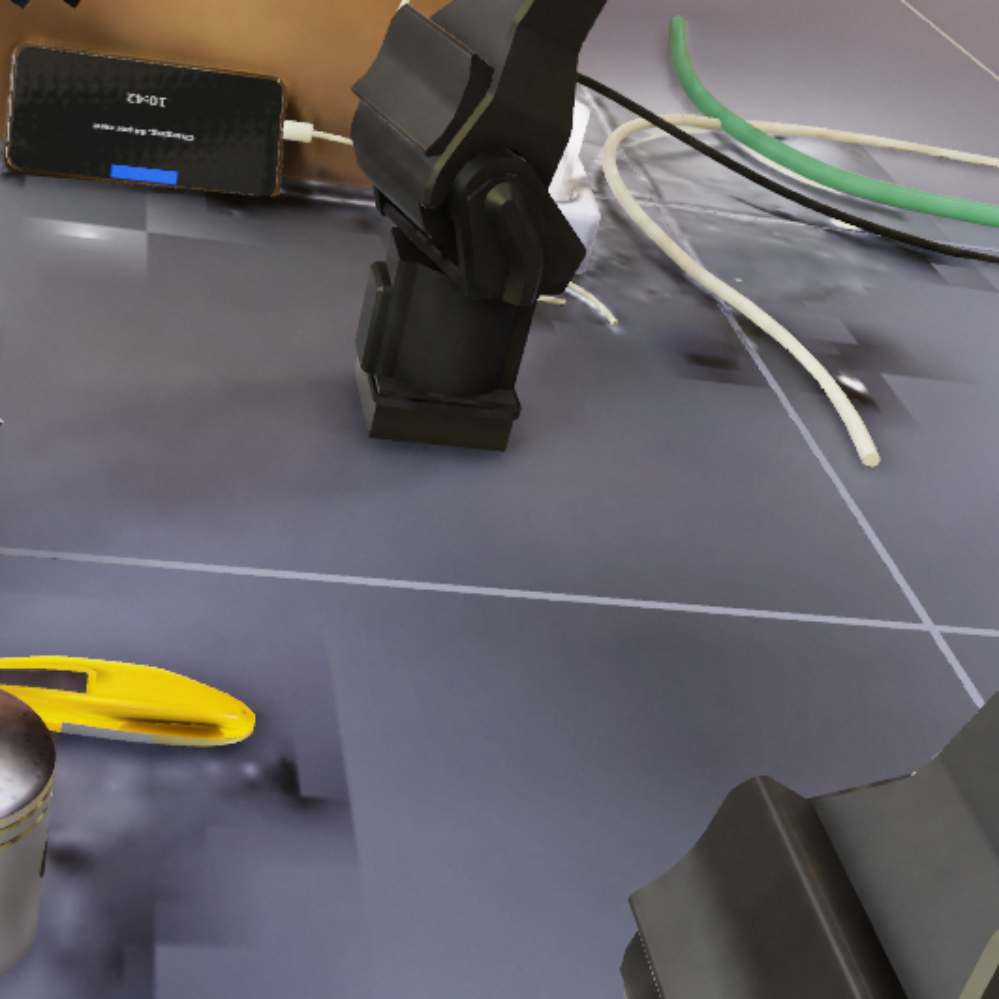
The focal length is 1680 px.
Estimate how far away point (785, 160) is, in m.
1.119
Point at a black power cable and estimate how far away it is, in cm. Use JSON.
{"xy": [586, 81], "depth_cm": 100.7}
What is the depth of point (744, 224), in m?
1.028
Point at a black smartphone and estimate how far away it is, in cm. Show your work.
Location: (143, 145)
Opposite edges: (140, 185), (151, 60)
Size in pixels = sqrt((151 - 140)^2 + (185 - 60)^2) = 125 px
Real size: about 6.9 cm
Depth = focal length * real size / size in pixels = 1680 * 6.9 / 125 = 92.7 cm
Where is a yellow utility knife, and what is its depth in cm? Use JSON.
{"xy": [119, 699], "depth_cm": 53.1}
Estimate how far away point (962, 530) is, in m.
0.755
